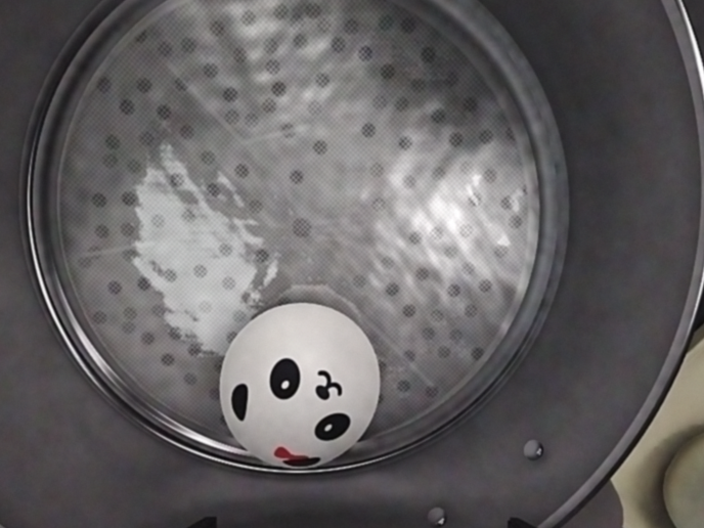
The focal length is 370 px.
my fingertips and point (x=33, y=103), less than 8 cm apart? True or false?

False

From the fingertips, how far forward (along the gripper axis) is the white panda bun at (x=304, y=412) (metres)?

Approximately 0.036 m.

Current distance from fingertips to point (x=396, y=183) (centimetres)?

It measures 12.9 cm.

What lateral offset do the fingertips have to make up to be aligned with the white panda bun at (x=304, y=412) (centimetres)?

Maybe 2.0 cm to the left.

